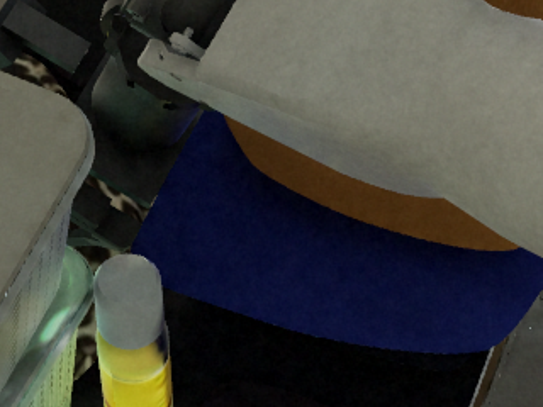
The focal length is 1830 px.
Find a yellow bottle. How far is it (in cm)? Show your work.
Pixel: (139, 402)
Endpoints: (103, 395), (172, 390)
Apparent size = √((172 - 103)² + (395 - 390)²) = 69 px
Real size ≈ 3.9 cm
Depth = focal length · real size / apparent size = 1830 · 3.9 / 69 = 103.4 cm
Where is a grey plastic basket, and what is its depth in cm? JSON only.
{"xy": [21, 301], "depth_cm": 88.0}
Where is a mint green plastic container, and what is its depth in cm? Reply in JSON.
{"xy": [31, 363], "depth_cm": 94.2}
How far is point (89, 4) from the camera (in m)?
1.16
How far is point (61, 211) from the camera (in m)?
0.85
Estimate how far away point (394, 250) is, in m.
1.07
